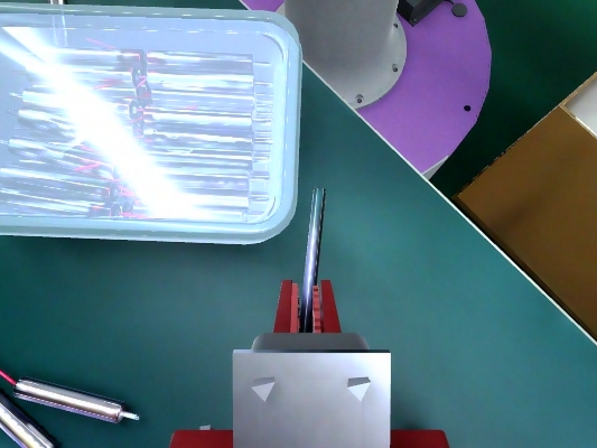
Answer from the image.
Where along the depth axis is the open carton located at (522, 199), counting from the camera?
0.713 m

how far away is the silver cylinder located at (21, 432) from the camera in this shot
0.240 m

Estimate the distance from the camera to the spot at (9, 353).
0.260 m

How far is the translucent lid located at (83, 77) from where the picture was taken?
0.233 m

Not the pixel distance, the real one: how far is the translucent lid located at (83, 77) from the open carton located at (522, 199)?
0.674 m

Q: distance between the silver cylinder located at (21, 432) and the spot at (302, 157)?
0.221 m

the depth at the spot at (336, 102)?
0.294 m

